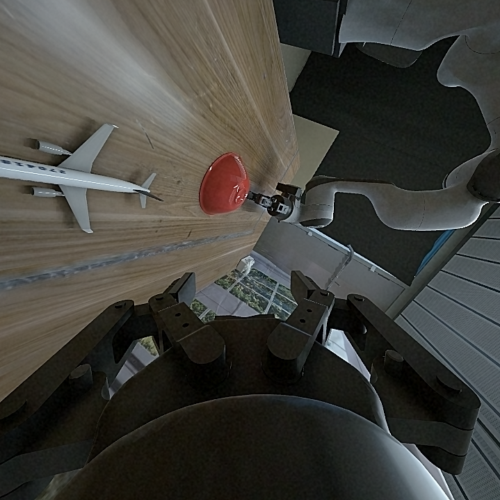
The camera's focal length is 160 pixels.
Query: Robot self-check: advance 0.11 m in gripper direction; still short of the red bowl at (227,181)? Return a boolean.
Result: True
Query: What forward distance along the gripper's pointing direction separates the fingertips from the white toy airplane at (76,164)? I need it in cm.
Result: 3.8 cm or so.
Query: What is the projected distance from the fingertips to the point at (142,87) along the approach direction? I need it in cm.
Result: The point at (142,87): 6.8 cm.
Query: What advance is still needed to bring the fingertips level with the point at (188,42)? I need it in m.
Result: About 0.090 m along the axis.
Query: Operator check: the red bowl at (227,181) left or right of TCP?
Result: Left, judging by the image.
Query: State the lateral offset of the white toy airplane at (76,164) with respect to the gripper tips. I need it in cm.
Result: Approximately 16.5 cm to the left.
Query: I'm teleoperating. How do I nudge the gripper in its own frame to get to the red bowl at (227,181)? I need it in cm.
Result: Move 3.3 cm to the left, 12.1 cm up and 22.2 cm forward.
